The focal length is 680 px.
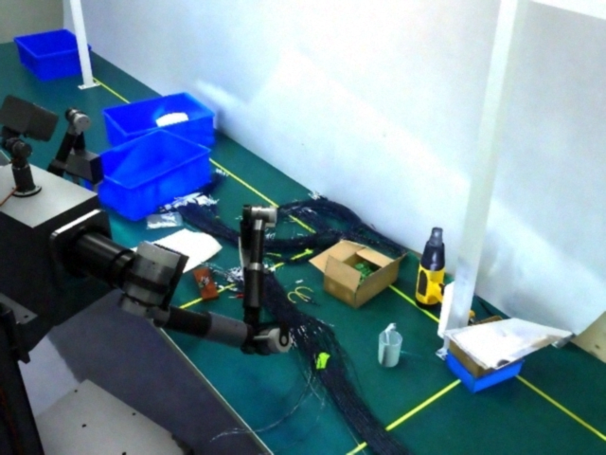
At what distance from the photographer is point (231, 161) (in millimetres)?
2940

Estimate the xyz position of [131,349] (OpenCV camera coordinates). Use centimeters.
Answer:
(-76.6, 54.3, 302.9)

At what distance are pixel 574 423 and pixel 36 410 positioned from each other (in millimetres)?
2033

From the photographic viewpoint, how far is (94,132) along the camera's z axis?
3.172 metres

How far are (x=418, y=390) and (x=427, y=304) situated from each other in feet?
1.108

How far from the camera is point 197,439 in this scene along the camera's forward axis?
261.5 cm

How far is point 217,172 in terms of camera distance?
2.830m

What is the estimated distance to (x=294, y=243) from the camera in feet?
7.771

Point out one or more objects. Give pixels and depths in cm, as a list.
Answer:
- translucent container (392, 355): 187.4 cm
- open cardboard box (346, 277): 209.2 cm

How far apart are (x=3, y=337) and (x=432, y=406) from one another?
1.080m

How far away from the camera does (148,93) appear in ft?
11.760

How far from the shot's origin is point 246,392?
181.5 centimetres

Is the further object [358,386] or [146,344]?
[146,344]

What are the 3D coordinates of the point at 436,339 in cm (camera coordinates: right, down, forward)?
(39.2, 33.0, 200.0)

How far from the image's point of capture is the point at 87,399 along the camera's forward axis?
2.280m

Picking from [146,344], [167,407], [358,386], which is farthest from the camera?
[146,344]

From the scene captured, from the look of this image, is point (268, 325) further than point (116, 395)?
No

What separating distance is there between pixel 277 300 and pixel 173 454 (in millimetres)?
572
